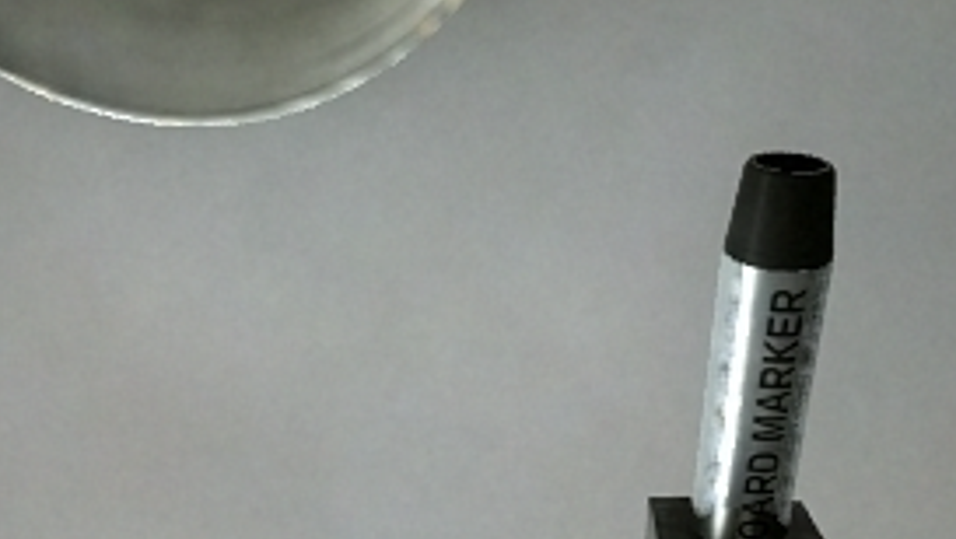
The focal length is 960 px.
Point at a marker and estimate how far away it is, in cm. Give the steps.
Location: (758, 418)
Edges: (704, 408), (804, 422)
Apparent span = √((804 - 704)² + (422 - 408)²) = 101 px
True span ≈ 1.4 cm
Distance = focal length · true span / apparent span = 960 · 1.4 / 101 = 13.3 cm
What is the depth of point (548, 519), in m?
0.266
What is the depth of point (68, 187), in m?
0.232
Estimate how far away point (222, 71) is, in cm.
16.2
